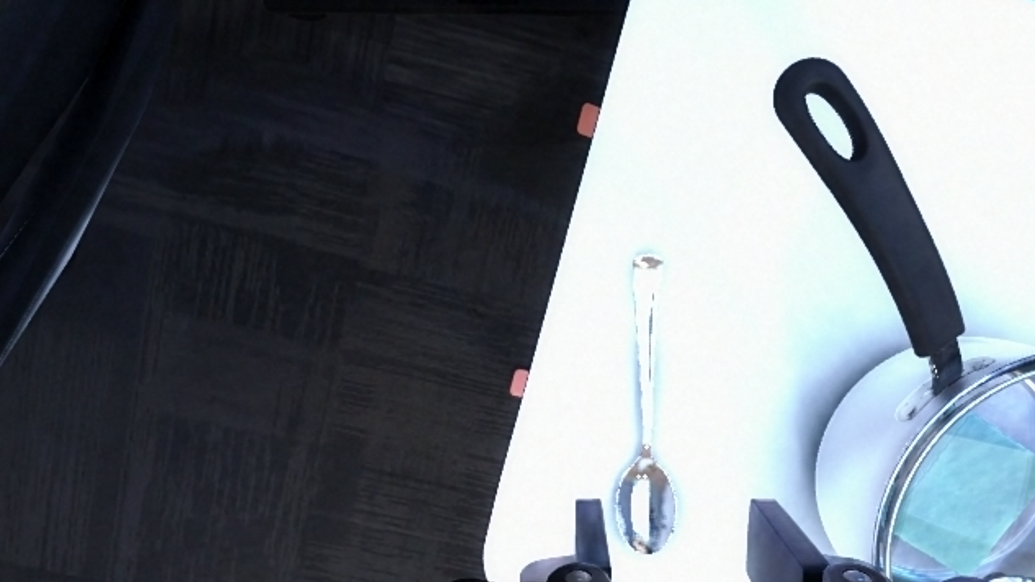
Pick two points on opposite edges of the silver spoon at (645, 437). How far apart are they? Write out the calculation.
Actual size ≈ 17.3 cm
Edge pixels: (645, 255), (645, 554)
Size in pixels = 554 - 255 = 299 px
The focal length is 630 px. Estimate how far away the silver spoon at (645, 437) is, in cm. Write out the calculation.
Distance = focal length * actual size / size in pixels = 630 * 17.3 / 299 = 36.5 cm
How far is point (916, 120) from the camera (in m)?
0.34
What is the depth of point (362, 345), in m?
0.98
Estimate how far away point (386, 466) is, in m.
1.01
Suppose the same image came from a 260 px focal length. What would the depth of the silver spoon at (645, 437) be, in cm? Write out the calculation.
Distance = focal length * actual size / size in pixels = 260 * 17.3 / 299 = 15.0 cm
